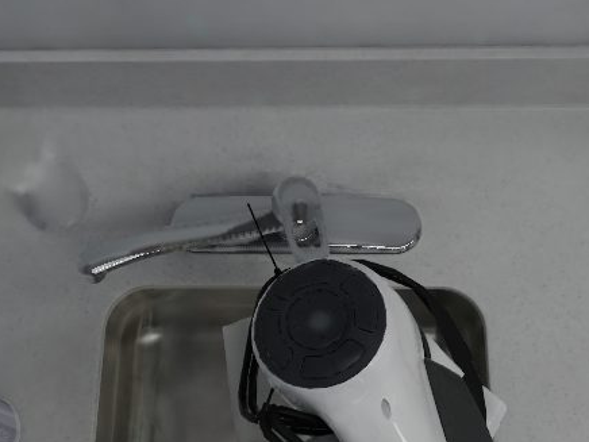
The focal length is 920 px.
Operator: If you measured straight from the tap base plate at (369, 219) to the chrome tap spout at (108, 254) with a ruler, what would you get?
Robot: 27.8 cm
Operator: If you measured straight from point (247, 164) to the chrome tap handle at (291, 195) with a ruler, what would you get?
Robot: 14.3 cm
Operator: If you measured straight from point (68, 254) to point (487, 3) with a ruler, what would you get?
Robot: 48.4 cm
Operator: If you measured straight from point (423, 269) to point (292, 322) with a ruler, what would you get?
Robot: 48.7 cm
